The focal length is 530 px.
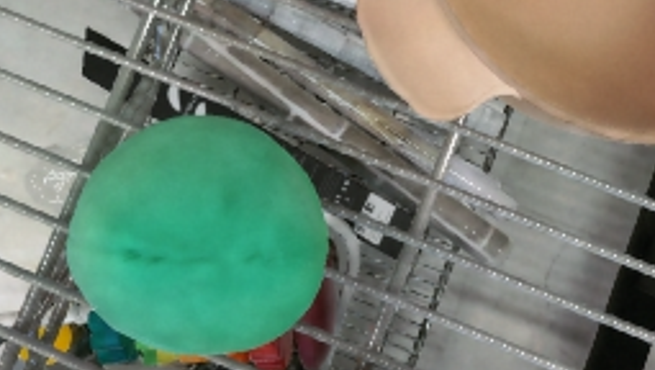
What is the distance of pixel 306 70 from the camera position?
0.574 feet

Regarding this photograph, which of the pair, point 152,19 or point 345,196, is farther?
point 345,196

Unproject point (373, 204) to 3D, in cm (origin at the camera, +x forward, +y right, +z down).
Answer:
(64.7, 5.5, 2.0)

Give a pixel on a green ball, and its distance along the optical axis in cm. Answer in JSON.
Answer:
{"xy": [224, 232], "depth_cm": 12.8}

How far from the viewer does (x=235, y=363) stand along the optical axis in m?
0.184

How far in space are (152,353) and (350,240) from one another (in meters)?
0.243

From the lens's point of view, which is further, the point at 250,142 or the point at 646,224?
the point at 646,224

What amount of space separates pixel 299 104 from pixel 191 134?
0.572 meters

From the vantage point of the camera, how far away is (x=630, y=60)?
0.540 feet

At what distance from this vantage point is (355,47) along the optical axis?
0.696 metres

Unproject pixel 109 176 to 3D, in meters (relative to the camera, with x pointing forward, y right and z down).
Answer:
(0.131, -0.054, -0.003)

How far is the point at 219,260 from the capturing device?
12.7 cm

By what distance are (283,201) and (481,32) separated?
0.277ft

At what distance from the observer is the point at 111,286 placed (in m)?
0.125

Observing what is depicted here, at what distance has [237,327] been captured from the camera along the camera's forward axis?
5.34 inches

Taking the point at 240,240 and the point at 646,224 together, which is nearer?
the point at 240,240

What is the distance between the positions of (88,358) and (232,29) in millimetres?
451

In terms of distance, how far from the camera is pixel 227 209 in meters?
0.129
